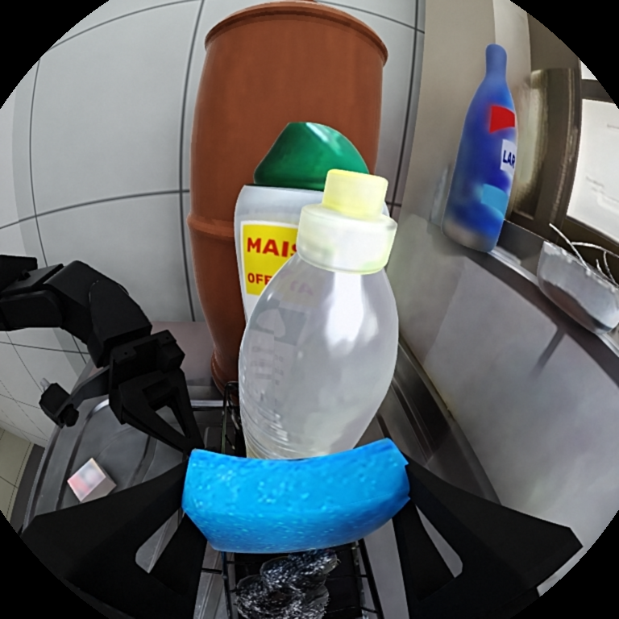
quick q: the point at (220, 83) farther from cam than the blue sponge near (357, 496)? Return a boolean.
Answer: True
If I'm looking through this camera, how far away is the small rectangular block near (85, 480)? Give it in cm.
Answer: 14.7
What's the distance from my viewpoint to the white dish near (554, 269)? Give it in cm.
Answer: 12.2
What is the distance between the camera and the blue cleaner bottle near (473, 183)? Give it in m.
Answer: 0.181
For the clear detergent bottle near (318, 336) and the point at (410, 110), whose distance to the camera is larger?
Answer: point at (410, 110)
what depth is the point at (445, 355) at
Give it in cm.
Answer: 28.6
